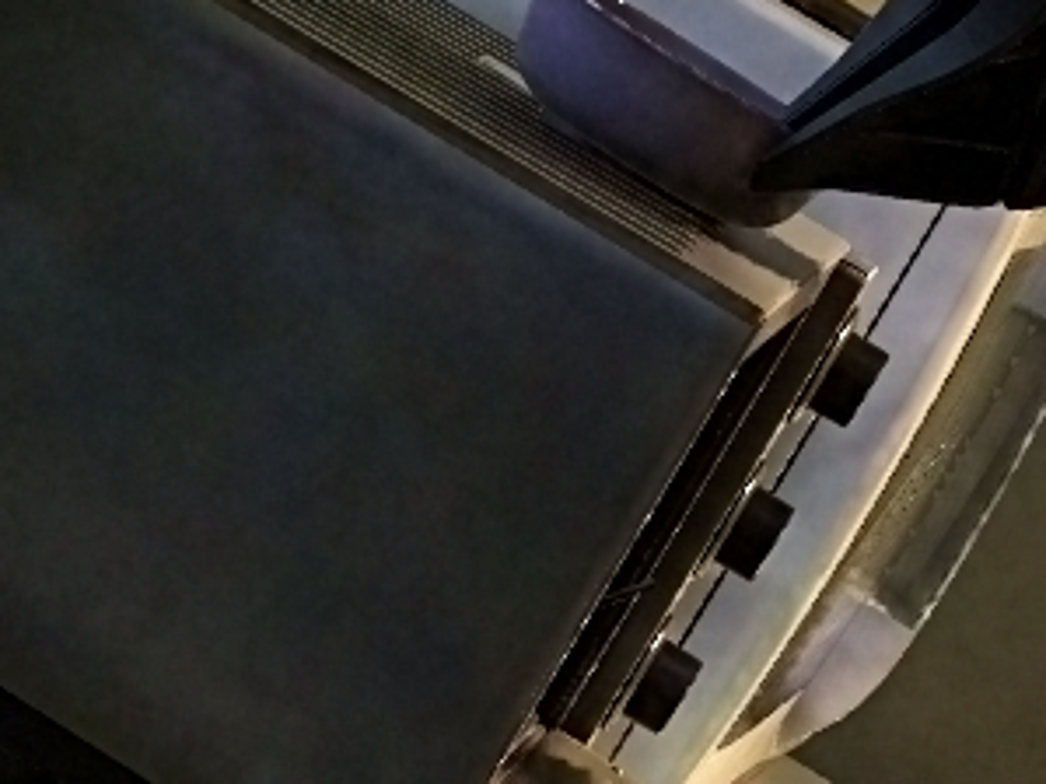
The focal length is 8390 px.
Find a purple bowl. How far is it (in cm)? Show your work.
Pixel: (585, 82)
Edges: (521, 21), (804, 202)
Size in the image = √((804 - 521)² + (202 - 21)²) = 336 px
Actual size ≈ 10.3 cm
Depth = focal length · actual size / size in the image = 8390 · 10.3 / 336 = 257.2 cm
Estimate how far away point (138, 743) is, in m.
2.455
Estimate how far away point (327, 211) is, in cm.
244.2
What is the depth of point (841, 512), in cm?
290.7
